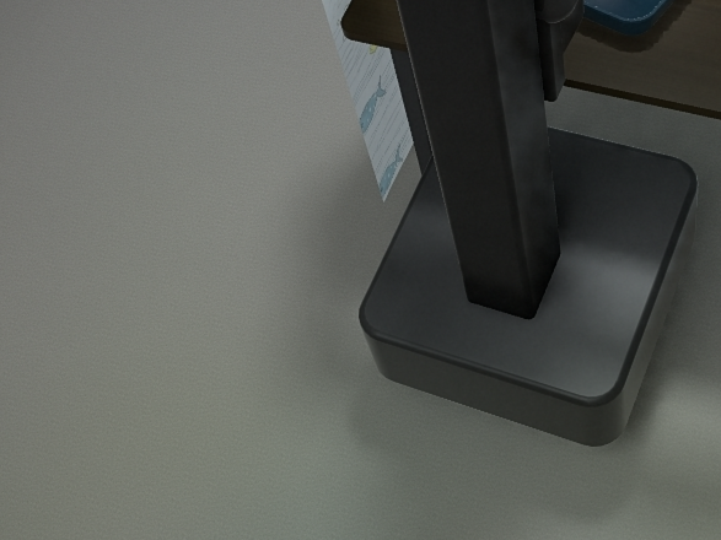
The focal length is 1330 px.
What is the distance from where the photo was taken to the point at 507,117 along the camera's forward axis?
86.08 inches

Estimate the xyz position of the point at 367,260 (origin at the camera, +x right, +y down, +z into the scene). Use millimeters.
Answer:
(18, -23, 3290)

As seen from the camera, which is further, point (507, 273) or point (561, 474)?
point (561, 474)

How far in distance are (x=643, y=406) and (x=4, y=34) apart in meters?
2.167

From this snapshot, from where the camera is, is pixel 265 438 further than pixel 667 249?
Yes

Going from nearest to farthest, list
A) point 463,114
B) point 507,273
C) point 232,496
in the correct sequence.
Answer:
point 463,114 < point 507,273 < point 232,496

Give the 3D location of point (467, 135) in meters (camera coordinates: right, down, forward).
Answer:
(0.179, -0.226, 2.242)

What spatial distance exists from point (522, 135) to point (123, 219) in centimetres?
149.7

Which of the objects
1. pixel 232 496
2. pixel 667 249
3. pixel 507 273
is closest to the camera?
pixel 507 273

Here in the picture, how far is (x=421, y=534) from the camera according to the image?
291.9 cm

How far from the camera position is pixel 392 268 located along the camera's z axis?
9.461 feet

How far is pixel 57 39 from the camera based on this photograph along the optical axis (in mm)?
3859

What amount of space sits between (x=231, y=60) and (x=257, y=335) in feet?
2.885

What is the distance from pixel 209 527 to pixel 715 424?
1137 millimetres

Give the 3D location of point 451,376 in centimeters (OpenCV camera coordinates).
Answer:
(19.0, 22.3, 281.8)

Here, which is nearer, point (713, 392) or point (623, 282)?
point (623, 282)

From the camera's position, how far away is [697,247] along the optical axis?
10.326ft

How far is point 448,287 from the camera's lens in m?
2.835

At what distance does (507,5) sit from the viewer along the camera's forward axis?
2022mm

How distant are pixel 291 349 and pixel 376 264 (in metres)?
0.298

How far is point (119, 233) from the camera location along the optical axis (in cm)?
346.7

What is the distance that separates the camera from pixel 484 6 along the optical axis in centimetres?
193.0

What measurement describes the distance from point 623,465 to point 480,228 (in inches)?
28.72
